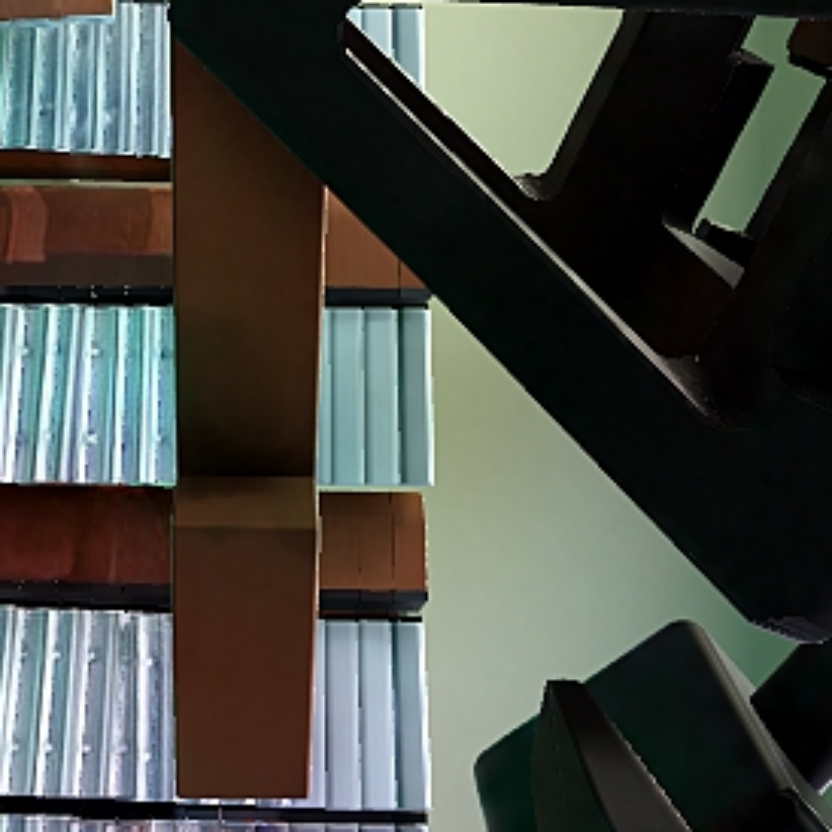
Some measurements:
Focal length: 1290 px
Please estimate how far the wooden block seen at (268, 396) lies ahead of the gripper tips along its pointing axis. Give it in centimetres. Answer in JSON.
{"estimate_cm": 2.7}
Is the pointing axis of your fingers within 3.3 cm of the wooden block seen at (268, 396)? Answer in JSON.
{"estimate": true}
